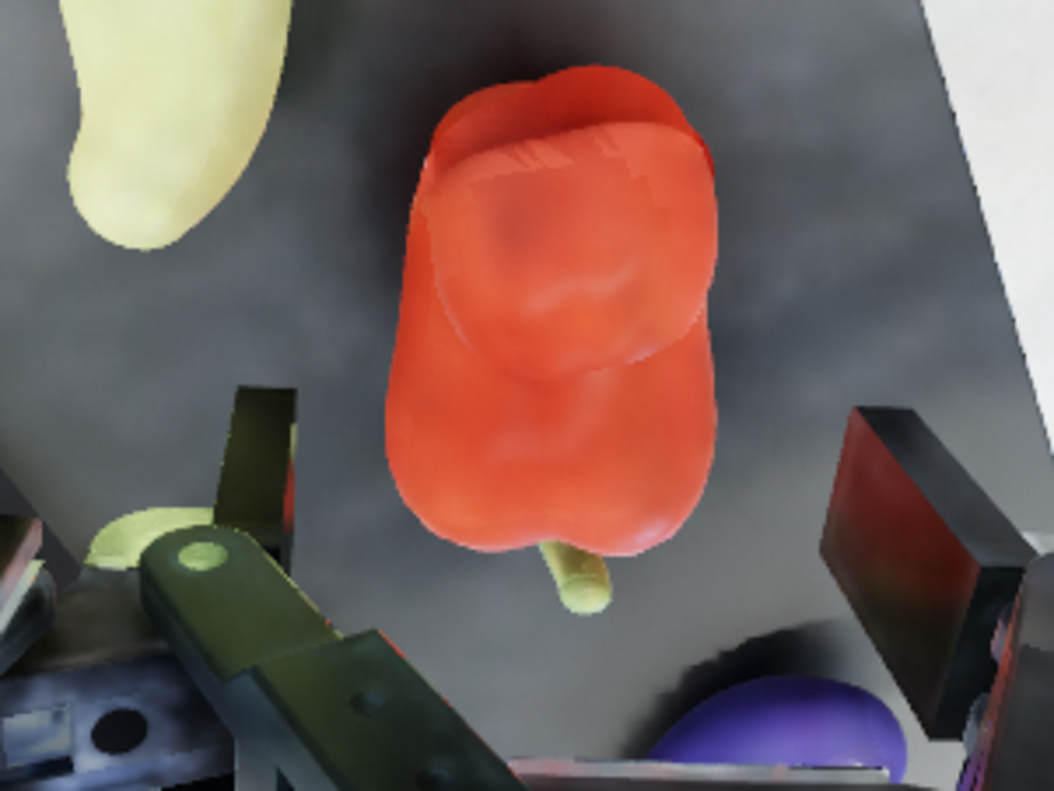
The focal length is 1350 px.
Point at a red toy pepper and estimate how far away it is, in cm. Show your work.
Pixel: (523, 383)
Edges: (395, 339), (709, 339)
Span in the image = 709 - 395 = 314 px
Real span ≈ 4.1 cm
Depth = focal length · real span / span in the image = 1350 · 4.1 / 314 = 17.6 cm
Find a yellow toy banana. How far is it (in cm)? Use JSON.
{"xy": [169, 85], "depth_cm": 15.9}
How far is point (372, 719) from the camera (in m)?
0.10
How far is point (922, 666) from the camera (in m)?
0.14
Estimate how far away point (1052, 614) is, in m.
0.12
